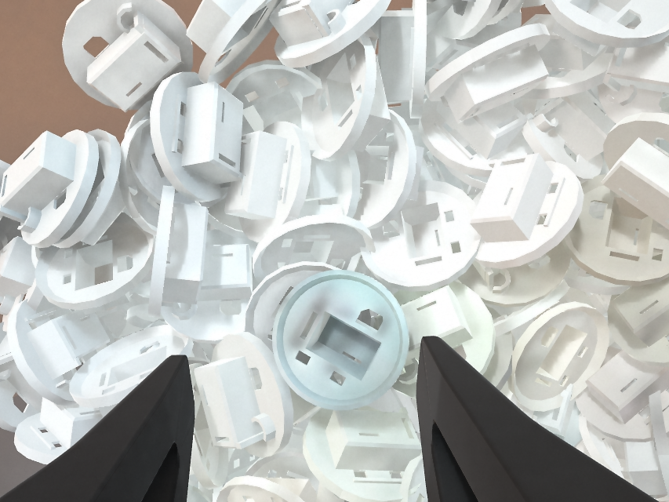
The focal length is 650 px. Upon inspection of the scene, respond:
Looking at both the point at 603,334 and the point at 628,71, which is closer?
the point at 628,71

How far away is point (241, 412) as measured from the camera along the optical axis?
0.530 ft

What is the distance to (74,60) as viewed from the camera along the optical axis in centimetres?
17.0

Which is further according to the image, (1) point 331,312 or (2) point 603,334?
(2) point 603,334

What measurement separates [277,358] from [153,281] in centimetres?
3.5

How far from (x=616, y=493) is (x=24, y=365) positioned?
5.92 inches

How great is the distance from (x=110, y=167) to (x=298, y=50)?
5.5 centimetres

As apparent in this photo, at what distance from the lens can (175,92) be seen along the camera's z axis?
15.9 centimetres

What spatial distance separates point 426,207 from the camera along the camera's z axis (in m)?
0.180

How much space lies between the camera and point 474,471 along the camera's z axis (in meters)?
0.079

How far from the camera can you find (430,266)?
0.554 ft

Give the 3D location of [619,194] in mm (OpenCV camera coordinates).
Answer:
(73, -15, 167)

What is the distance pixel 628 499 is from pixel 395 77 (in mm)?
129

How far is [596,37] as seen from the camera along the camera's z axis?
147 mm

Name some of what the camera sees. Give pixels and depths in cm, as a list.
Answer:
- white plastic cap (326, 303): 15.8 cm

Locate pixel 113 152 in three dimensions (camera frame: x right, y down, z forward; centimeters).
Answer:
(-5.6, -2.5, 16.4)

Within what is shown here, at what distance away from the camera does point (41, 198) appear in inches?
6.62
